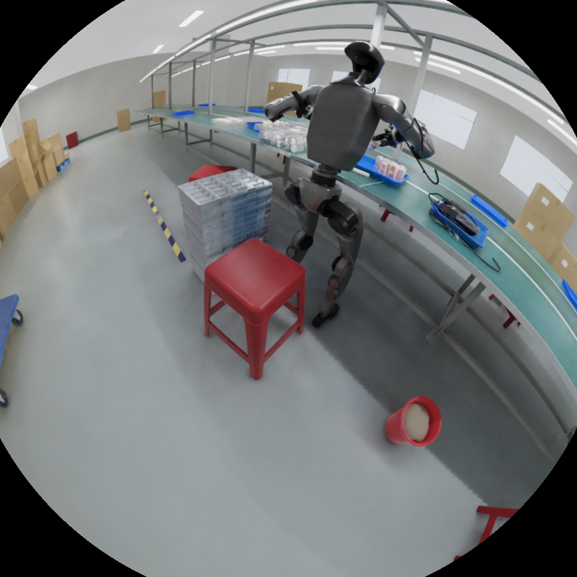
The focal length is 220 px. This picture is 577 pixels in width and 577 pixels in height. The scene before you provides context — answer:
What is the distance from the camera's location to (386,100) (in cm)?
43.3

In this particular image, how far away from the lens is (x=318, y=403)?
930 mm

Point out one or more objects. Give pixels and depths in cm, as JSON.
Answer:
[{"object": "white metal post", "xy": [376, 45], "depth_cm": 57.4}, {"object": "black equipment bag", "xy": [469, 228], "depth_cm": 63.3}, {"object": "red container", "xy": [417, 412], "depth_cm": 76.5}]

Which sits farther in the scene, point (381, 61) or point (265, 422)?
point (265, 422)

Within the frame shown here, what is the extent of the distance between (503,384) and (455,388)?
606 millimetres

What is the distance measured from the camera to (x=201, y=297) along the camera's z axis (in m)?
1.221

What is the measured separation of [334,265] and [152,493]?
131.9 cm

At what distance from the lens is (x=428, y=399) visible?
0.776 meters

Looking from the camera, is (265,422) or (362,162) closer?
(265,422)

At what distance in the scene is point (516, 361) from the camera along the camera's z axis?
1011 millimetres

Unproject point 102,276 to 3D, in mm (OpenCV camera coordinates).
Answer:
(-1306, -74, 1192)

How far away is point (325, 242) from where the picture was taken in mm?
1712

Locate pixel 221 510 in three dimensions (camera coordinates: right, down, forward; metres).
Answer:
(-0.262, 0.889, 0.553)

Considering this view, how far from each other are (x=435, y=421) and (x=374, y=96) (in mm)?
1255

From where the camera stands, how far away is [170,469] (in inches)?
24.65

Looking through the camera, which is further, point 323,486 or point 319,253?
point 319,253

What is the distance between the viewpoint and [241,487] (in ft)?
2.100

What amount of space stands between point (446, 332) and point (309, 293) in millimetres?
894
